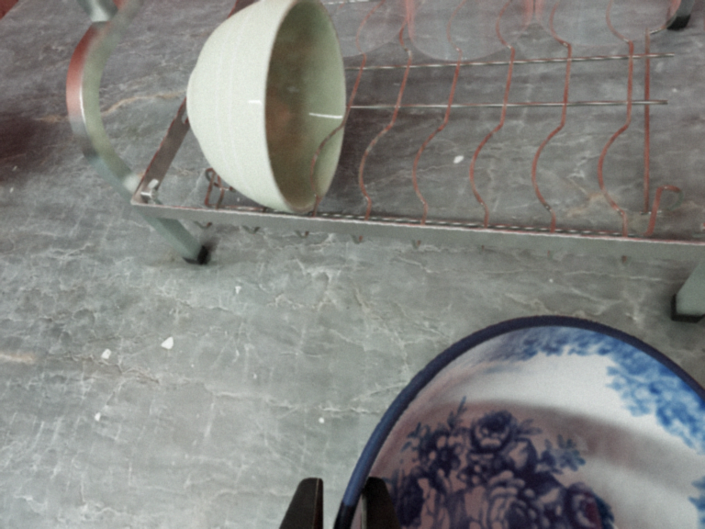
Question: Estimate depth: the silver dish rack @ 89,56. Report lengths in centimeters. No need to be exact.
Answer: It's 25cm away.

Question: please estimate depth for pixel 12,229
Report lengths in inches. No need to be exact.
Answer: The depth is 17in.

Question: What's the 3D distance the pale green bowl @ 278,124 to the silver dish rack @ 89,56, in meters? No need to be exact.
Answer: Somewhere around 0.11m.

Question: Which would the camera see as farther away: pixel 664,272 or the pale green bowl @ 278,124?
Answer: The pale green bowl @ 278,124 is the farther one.

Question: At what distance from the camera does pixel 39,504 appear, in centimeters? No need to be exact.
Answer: Depth: 30cm.

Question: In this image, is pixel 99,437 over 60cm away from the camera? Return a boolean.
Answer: False

